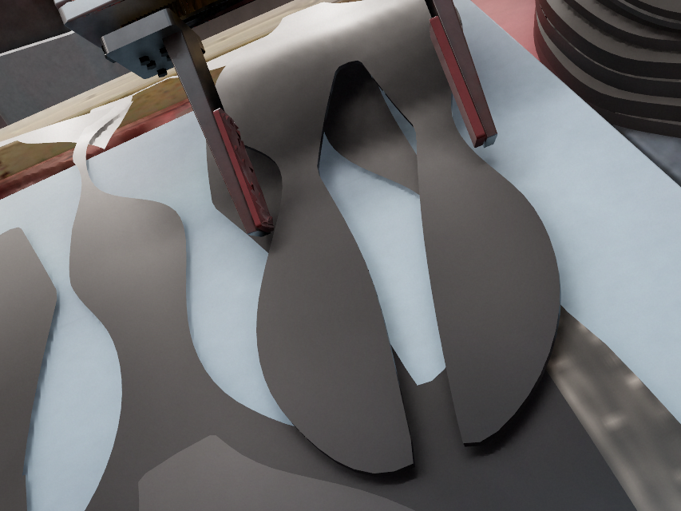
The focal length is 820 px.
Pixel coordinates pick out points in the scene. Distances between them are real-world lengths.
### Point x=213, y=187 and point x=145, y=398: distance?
roughly 10.8 centimetres

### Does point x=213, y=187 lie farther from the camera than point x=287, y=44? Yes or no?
no

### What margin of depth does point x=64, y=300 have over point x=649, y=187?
roughly 6.7 centimetres

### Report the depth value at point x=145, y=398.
roughly 25.8 centimetres

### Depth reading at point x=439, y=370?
roughly 22.8 centimetres

